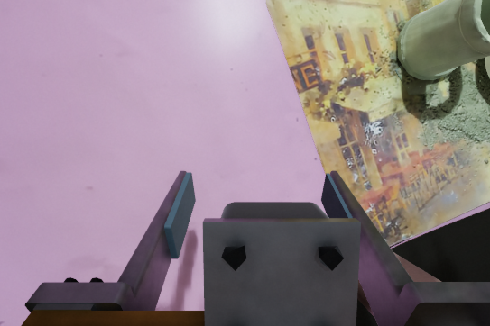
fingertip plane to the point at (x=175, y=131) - 0.10 metres.
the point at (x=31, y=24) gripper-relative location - Left by 0.20 metres / up by 0.08 metres / forward by 0.13 metres.
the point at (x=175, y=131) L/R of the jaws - Left.
